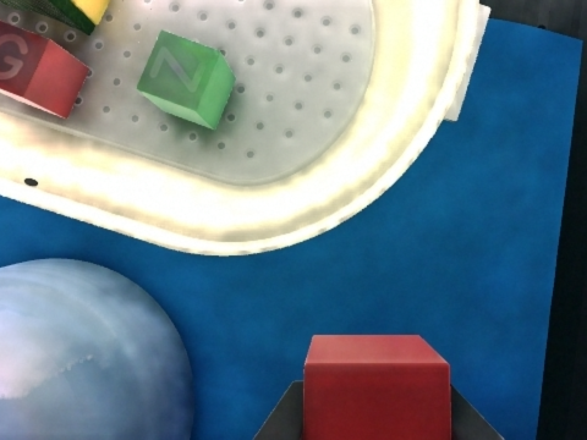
EE-frame vertical error the red cube at (25, 75)	up 3 inches
the green cube at (171, 80) offset from the gripper tips along pointing direction	4 inches
L/R offset from the gripper to the red cube at (25, 75)	left 6 inches
